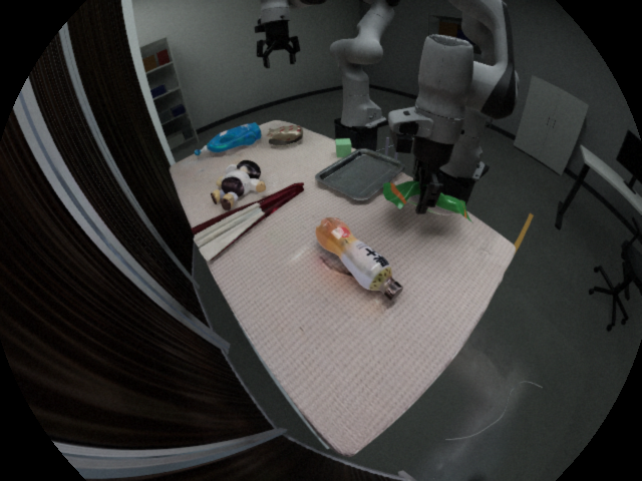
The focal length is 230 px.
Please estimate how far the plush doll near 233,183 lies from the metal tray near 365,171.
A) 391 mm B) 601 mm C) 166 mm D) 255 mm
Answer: A
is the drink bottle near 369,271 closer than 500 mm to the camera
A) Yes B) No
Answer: A
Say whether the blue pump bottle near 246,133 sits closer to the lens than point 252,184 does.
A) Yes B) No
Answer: B
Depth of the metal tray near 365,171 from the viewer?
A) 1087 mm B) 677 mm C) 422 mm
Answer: B
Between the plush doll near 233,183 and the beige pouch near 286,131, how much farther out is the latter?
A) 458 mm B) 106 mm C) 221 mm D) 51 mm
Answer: C
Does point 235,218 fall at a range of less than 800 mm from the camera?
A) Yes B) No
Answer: A
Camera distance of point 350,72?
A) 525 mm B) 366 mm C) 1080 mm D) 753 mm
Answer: D
